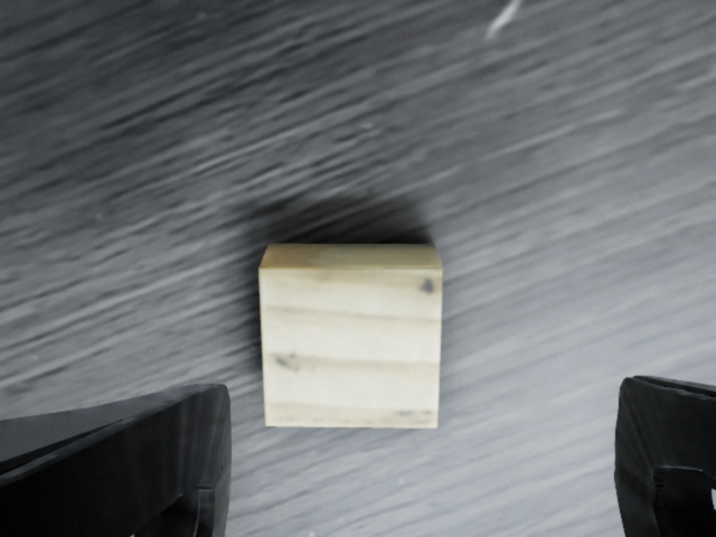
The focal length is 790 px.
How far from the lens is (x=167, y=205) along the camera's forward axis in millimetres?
138

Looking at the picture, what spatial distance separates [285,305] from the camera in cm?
12.9

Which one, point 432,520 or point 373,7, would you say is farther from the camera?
point 432,520

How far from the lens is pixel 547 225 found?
13.9 centimetres

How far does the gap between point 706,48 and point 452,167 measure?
0.149ft

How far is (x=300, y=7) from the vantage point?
5.06 inches

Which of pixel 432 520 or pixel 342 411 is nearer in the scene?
pixel 342 411

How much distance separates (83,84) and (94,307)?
4.0cm

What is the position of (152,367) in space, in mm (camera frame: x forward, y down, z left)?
(148, 18, 38)

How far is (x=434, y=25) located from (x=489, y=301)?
0.049m

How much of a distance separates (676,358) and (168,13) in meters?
0.108

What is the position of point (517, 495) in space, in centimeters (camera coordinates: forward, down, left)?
(15.6, 4.4, -3.1)

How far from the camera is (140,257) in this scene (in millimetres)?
141

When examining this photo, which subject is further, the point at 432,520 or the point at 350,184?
the point at 432,520

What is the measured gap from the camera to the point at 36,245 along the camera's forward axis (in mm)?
141

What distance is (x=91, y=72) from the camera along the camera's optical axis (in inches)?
5.18

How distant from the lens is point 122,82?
0.132 meters

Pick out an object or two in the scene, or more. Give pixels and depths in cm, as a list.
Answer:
- small natural wood cube (348,301): 12.9 cm
